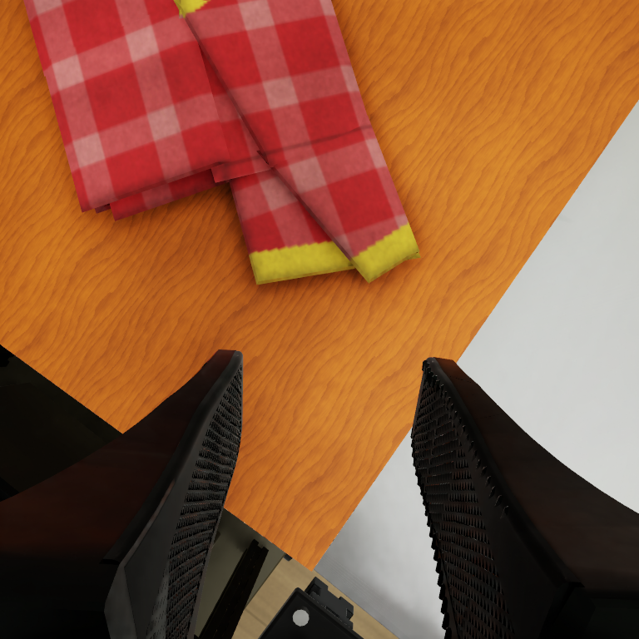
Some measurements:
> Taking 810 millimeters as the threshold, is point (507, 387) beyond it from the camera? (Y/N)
N.
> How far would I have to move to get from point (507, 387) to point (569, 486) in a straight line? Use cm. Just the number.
29.5
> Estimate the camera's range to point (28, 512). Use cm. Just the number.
6.0
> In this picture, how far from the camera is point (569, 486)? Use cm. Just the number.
7.2
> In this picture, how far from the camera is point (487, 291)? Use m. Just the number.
0.264
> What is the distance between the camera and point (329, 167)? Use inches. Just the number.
10.2
